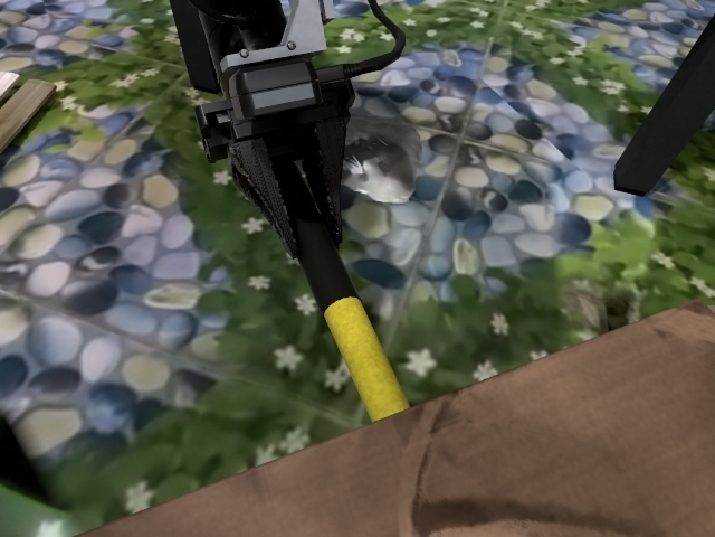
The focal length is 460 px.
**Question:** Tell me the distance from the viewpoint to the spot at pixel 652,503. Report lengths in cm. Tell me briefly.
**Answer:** In this image, the depth of the spot at pixel 652,503 is roughly 14.3 cm.

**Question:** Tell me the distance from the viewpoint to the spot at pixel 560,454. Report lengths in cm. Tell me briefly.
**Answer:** In this image, the depth of the spot at pixel 560,454 is roughly 15.0 cm.

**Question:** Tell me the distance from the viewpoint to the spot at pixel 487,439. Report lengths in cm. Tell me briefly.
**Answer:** In this image, the depth of the spot at pixel 487,439 is roughly 15.2 cm.

